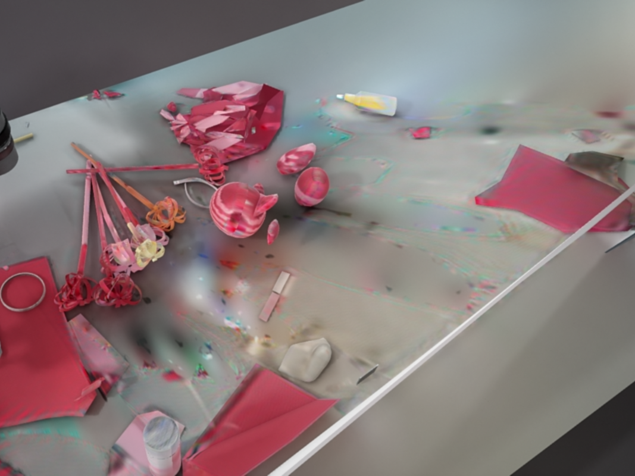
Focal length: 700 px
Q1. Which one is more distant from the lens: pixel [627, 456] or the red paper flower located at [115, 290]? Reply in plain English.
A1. Pixel [627, 456], I'd say.

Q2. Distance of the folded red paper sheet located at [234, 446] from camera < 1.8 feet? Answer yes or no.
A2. No.

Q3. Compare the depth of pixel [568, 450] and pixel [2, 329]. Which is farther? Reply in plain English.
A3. Pixel [568, 450] lies farther out.

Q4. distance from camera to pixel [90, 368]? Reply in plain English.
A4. Its depth is about 4.4 feet.

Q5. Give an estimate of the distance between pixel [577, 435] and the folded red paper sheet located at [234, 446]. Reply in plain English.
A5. ~4.6 feet

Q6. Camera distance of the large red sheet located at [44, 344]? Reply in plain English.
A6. About 4.3 feet.

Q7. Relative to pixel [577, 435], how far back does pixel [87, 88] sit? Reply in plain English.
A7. by 1.3 feet

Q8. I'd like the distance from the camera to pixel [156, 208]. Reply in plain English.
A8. Roughly 4.9 feet.

